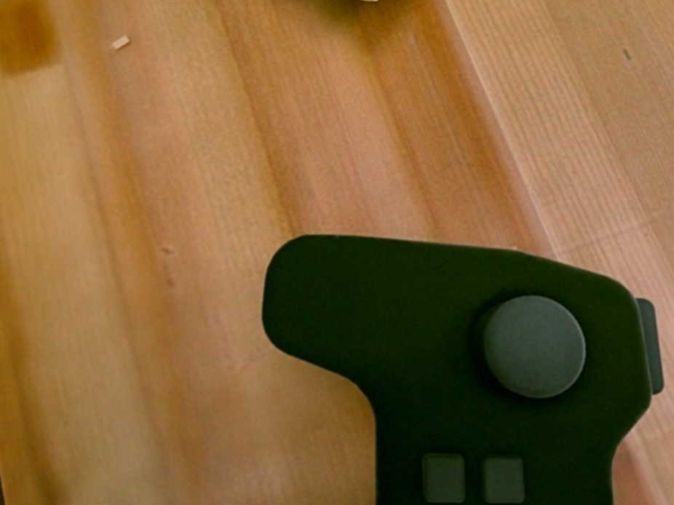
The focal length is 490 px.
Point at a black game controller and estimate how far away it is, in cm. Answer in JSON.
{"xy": [549, 383], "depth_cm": 10.3}
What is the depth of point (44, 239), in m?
0.205
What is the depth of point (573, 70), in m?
0.226
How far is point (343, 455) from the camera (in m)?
0.189
